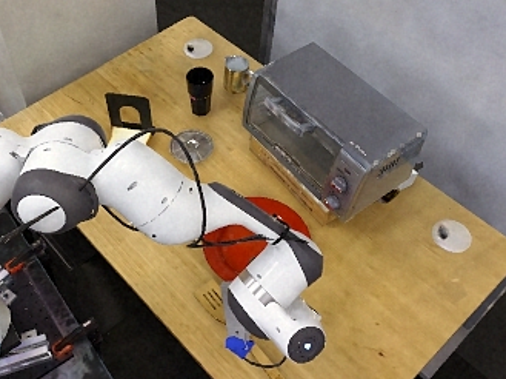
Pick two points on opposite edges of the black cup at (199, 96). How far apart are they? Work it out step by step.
Physical size ≈ 13.6 cm
Edges: (199, 66), (199, 115)
Size in pixels = 115 − 66 = 49 px
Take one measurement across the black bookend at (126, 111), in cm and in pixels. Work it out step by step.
Physical size ≈ 11.7 cm
Edges: (108, 109), (150, 114)
Size in pixels = √((150 − 108)² + (114 − 109)²) = 42 px
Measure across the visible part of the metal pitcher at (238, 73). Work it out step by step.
Physical size ≈ 11.0 cm
Edges: (238, 55), (238, 93)
Size in pixels = 93 − 55 = 38 px
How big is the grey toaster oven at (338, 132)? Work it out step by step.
Physical size ≈ 42.4 cm
Edges: (268, 64), (396, 187)
Size in pixels = √((396 − 268)² + (187 − 64)²) = 178 px
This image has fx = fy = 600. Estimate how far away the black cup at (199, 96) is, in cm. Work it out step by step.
Distance = focal length × physical size ÷ size in pixels = 600 × 13.6 ÷ 49 = 166.5 cm
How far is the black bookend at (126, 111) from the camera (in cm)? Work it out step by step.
Distance = focal length × physical size ÷ size in pixels = 600 × 11.7 ÷ 42 = 167.1 cm
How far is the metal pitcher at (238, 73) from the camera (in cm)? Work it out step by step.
Distance = focal length × physical size ÷ size in pixels = 600 × 11.0 ÷ 38 = 173.7 cm
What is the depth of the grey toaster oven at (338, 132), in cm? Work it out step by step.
Distance = focal length × physical size ÷ size in pixels = 600 × 42.4 ÷ 178 = 142.9 cm
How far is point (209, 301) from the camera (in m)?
1.342
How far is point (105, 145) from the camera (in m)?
0.963
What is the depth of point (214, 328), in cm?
130.9
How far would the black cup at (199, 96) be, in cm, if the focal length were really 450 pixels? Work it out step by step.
Distance = focal length × physical size ÷ size in pixels = 450 × 13.6 ÷ 49 = 124.9 cm
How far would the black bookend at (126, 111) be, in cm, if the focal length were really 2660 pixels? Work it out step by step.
Distance = focal length × physical size ÷ size in pixels = 2660 × 11.7 ÷ 42 = 741.0 cm
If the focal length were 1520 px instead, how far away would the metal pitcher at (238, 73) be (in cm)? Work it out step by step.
Distance = focal length × physical size ÷ size in pixels = 1520 × 11.0 ÷ 38 = 440.0 cm
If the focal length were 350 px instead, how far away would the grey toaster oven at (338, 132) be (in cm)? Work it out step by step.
Distance = focal length × physical size ÷ size in pixels = 350 × 42.4 ÷ 178 = 83.4 cm
